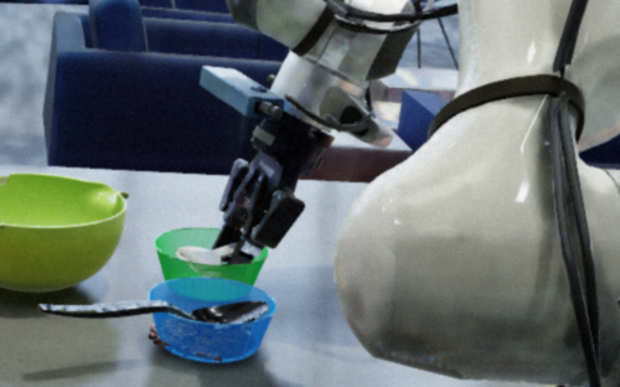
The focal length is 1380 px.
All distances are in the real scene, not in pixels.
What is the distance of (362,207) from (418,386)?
1.967 ft

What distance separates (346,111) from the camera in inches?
53.73

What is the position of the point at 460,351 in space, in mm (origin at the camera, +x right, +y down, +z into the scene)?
(71, 75, 658)

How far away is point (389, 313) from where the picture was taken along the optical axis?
652 mm

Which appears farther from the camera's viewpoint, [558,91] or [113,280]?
[113,280]

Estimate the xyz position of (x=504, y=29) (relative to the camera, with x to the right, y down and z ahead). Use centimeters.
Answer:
(10.1, -8.6, 73.1)

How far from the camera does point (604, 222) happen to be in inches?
25.88

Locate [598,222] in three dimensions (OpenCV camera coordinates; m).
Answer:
(0.134, 0.014, 0.657)

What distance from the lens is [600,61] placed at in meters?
0.71

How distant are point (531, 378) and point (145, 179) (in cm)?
116.6

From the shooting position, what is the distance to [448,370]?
67.4 centimetres

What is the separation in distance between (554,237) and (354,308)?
0.10m

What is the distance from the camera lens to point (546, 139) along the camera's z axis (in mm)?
680

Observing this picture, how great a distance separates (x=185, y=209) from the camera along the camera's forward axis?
1.69m

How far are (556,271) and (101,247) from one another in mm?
751

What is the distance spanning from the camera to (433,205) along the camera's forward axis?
2.153ft

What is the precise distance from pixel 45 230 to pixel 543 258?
728mm

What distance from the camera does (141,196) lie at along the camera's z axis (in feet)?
5.63

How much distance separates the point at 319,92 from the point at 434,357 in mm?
725
